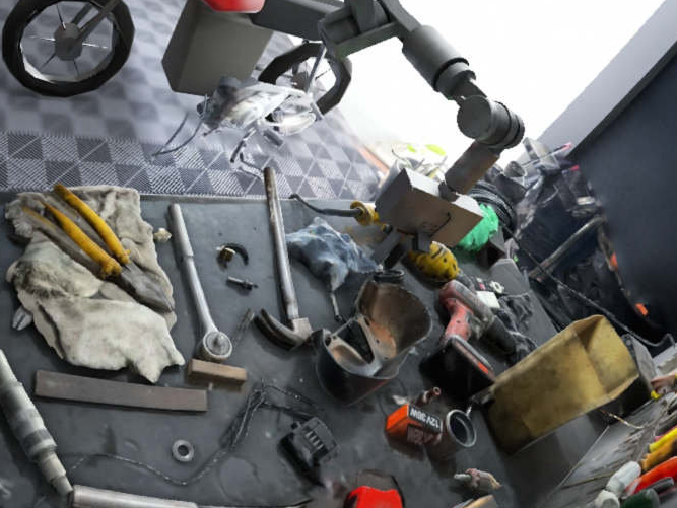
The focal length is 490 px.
distance camera the dark curved housing seen at column 399, row 316
Report lengths in mm.
Answer:
755 millimetres
distance camera the yellow tin seen at column 528, row 409
Report lengths in mm.
Answer:
725 millimetres
distance camera the silver stepped cylinder seen at column 42, row 442
Report lengths in mm.
Answer:
367 millimetres
